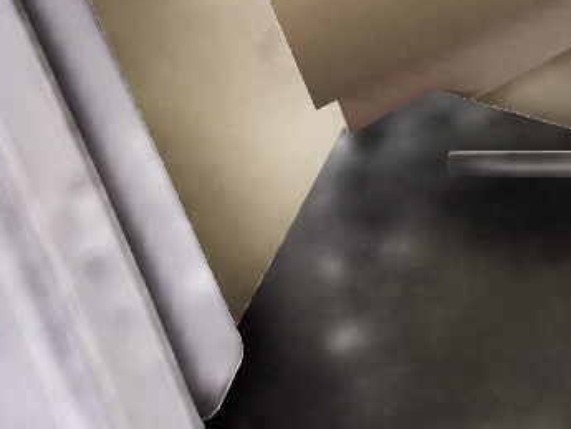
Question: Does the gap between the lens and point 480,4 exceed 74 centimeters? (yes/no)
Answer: No.

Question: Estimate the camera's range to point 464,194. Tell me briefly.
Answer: Point 464,194 is at a depth of 38.0 centimeters.

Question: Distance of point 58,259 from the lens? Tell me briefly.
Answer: Measured from the camera, point 58,259 is 35.0 centimeters away.

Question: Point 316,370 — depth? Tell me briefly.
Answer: Relative to the camera, point 316,370 sits at a depth of 36.8 centimeters.

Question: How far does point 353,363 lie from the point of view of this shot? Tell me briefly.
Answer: Seen from the camera, point 353,363 lies at a depth of 36.6 centimeters.

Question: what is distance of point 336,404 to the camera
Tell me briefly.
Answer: From the viewpoint of this photo, point 336,404 is 36.2 centimeters away.

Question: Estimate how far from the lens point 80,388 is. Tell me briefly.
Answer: In camera coordinates, point 80,388 has a depth of 35.1 centimeters.

